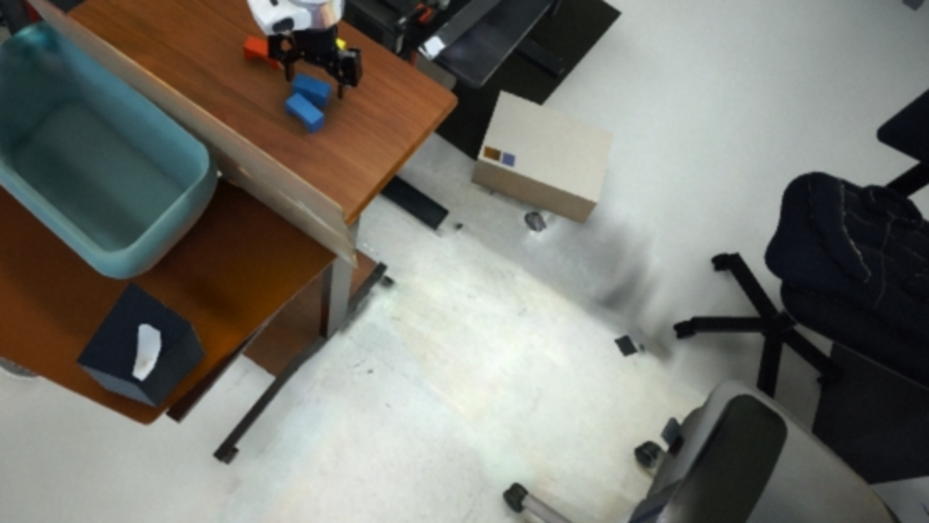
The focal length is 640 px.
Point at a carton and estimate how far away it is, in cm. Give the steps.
Position in the image: (565, 151)
Edge pixels: (484, 136), (603, 179)
Span in pixels = √((603 − 484)² + (179 − 136)²) = 127 px
True span ≈ 38.2 cm
Distance = focal length × true span ÷ span in pixels = 640 × 38.2 ÷ 127 = 192.5 cm
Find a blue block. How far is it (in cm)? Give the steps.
Position in the image: (309, 86)
Edge pixels: (292, 83), (330, 97)
Span in pixels = √((330 − 292)² + (97 − 83)²) = 40 px
True span ≈ 6.6 cm
Distance = focal length × true span ÷ span in pixels = 640 × 6.6 ÷ 40 = 105.6 cm
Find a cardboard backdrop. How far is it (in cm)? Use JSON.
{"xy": [268, 177], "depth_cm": 95.3}
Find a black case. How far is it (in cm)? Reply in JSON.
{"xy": [116, 356], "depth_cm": 85.9}
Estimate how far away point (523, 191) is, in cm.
194.8
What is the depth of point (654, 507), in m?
0.977
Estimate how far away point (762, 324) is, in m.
1.862
